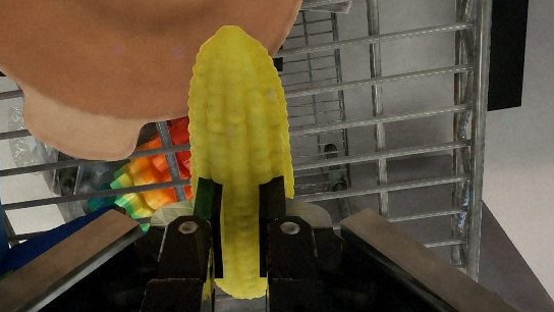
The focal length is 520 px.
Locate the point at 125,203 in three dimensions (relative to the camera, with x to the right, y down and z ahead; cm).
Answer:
(-20.8, 6.5, 71.2)

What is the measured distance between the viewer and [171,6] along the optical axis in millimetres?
211

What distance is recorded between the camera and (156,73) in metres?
0.206

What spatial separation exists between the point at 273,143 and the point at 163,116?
0.052m

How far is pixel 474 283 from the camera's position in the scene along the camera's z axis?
0.362 ft

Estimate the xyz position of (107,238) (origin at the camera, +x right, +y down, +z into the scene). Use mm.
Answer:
(-39, 19, 120)

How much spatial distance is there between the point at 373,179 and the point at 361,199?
2.77 inches

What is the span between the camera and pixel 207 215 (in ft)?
0.452

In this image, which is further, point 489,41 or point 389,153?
point 389,153

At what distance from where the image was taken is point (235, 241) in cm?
16.0

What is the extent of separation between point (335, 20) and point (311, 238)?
2.405 ft

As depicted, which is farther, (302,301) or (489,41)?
(489,41)

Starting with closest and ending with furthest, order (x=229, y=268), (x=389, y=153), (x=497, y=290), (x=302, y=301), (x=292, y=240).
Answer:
(x=302, y=301)
(x=292, y=240)
(x=229, y=268)
(x=389, y=153)
(x=497, y=290)

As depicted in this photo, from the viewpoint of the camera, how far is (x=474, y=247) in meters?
0.285

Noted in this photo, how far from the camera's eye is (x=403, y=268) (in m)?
0.114

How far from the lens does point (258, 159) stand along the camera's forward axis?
0.149 meters

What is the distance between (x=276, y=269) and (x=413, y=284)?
0.029m

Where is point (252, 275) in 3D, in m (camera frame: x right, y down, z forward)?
(-0.008, 0.038, 0.166)

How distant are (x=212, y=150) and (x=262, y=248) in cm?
3.1

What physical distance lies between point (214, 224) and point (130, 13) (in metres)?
0.115

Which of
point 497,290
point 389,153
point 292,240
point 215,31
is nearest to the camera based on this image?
point 292,240

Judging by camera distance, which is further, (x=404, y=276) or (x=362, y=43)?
(x=362, y=43)

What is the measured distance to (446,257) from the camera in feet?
2.778
